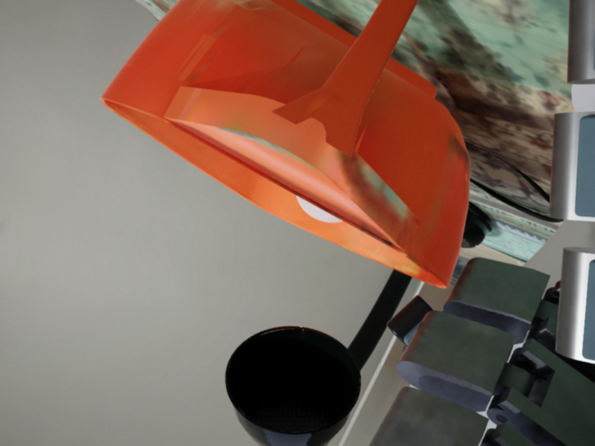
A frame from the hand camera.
[request] Checking: how far is the point at [358, 168] from the orange basket located at [243, 86], in inches? Use a full sentence.
[reply] The point at [358, 168] and the orange basket located at [243, 86] are 3.6 inches apart.
[request] Which lies at a shorter distance from the camera: the black desk lamp located at [290, 401] or the orange basket located at [243, 86]? Use a full sentence.
[reply] In this photo, of the black desk lamp located at [290, 401] and the orange basket located at [243, 86], the one closer to the camera is the orange basket.
[request] Answer this for the image: the point at [358, 168] closer to the camera than the point at [276, 369]? (Y/N)
[reply] Y.
